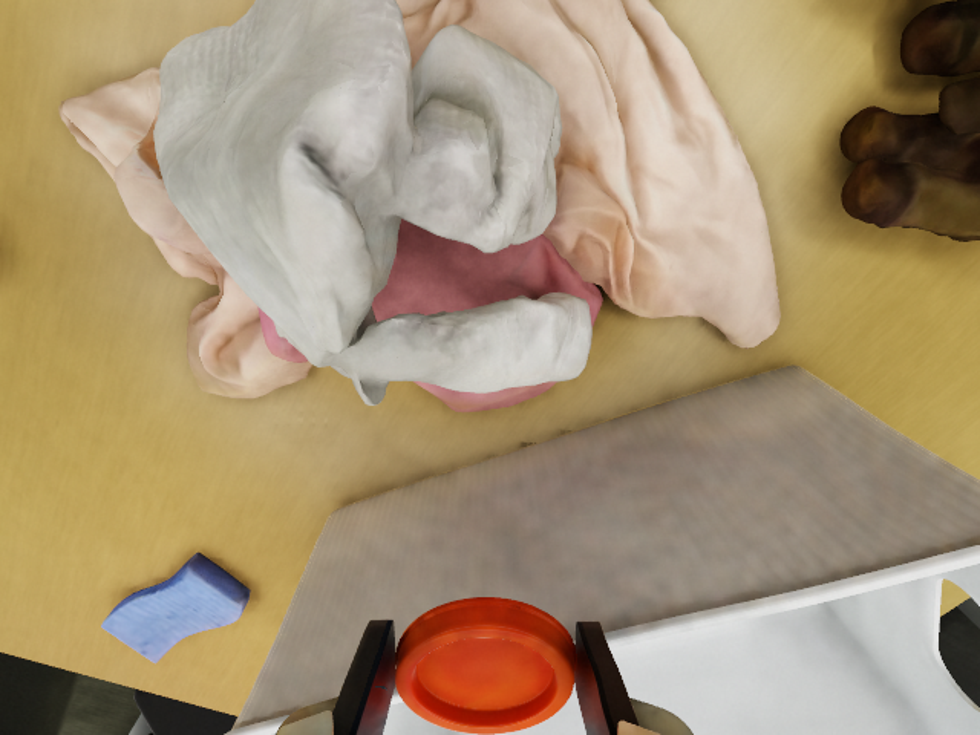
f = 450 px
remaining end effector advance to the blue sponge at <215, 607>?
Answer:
Around 0.218 metres
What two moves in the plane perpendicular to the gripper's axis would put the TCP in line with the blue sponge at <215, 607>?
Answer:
Left: 0.228 metres and down: 0.151 metres
